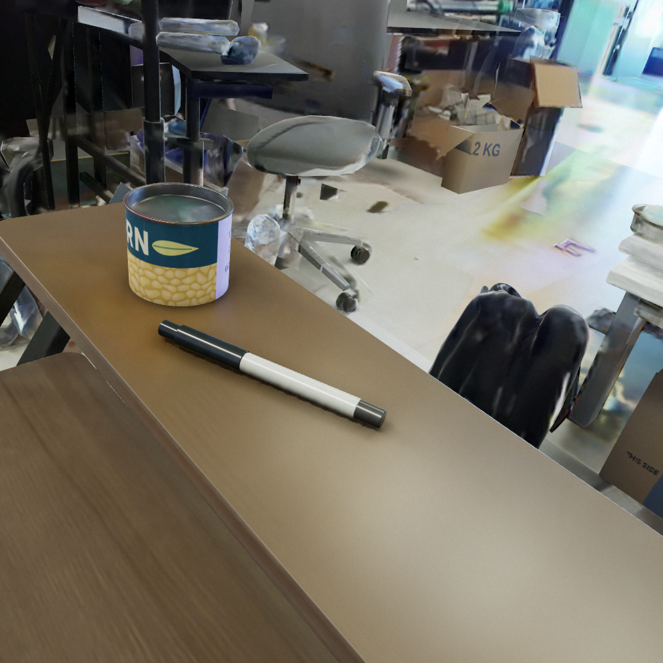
From this vantage point, how far off is the corn can at pixel [164, 240]? I need it in inches. Answer in JSON.
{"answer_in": 13}
What's the spatial distance between the corn can at pixel [164, 240] and the marker at pixel [271, 372]? I need it in inches. Answer in JSON.
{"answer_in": 4}
What's the camera depth reading for the marker at pixel [271, 372]? I need it in inches. Answer in JSON.
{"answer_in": 12}
what depth is the point at [189, 545] at
I need it in inches. Answer in JSON.
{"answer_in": 15}
I want to know how far the point at [636, 661] is from the camera. I need it in inches. Answer in JSON.
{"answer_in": 8}
What's the depth to the point at [307, 538]? I need it in inches. Answer in JSON.
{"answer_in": 9}
Checking: how far is the point at [386, 392] from my camera right now? I need it in inches. Answer in JSON.
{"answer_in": 13}
Estimate depth: the point at [156, 264]. I need it in inches. Answer in JSON.
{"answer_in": 14}
